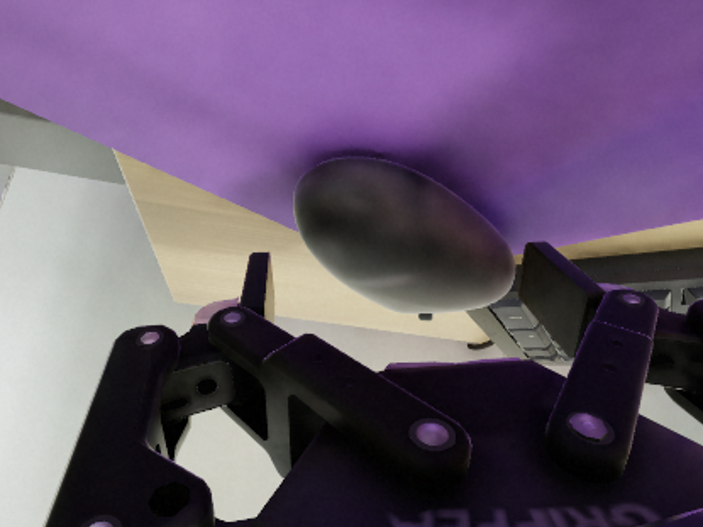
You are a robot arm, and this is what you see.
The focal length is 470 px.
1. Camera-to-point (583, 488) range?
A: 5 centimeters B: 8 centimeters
B
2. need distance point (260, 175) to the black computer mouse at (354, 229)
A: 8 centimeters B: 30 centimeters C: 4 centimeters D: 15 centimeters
C
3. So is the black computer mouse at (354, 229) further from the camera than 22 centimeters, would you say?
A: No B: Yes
A
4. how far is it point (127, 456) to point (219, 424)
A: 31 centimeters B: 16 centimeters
A
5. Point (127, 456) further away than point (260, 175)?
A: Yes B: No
B
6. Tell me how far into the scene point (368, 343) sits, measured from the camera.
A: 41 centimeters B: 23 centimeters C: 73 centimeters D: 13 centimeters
A
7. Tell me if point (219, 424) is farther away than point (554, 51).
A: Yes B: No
A
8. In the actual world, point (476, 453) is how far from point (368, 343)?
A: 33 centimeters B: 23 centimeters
A
